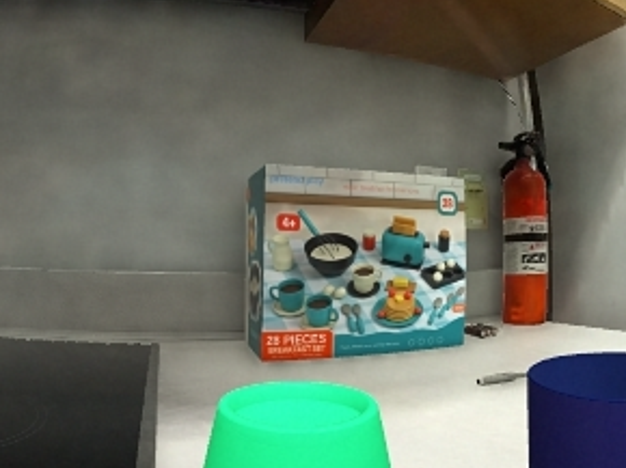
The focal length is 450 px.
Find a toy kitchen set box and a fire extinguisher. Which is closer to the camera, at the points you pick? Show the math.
Toy kitchen set box: at (357, 292), depth ≈ 55.5 cm
Fire extinguisher: at (519, 221), depth ≈ 74.1 cm
Compare the depths: 55.5 < 74.1
Answer: toy kitchen set box
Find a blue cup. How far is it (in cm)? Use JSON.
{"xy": [618, 449], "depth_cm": 10.5}
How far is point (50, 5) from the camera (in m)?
0.638
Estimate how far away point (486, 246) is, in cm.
83.2
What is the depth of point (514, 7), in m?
0.577
